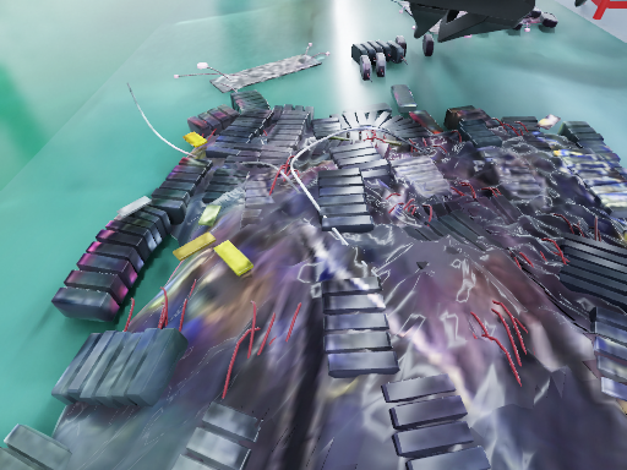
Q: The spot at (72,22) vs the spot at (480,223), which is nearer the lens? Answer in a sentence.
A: The spot at (480,223) is closer.
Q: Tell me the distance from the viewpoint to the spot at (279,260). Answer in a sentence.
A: The depth is 10.6 centimetres.
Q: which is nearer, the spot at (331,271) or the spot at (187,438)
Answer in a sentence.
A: The spot at (187,438) sits closer.
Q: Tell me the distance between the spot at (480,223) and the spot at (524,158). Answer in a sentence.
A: The distance is about 5.5 centimetres.
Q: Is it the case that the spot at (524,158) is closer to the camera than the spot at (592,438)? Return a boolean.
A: false
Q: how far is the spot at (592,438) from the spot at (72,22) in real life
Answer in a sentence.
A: The distance is about 50.1 centimetres.
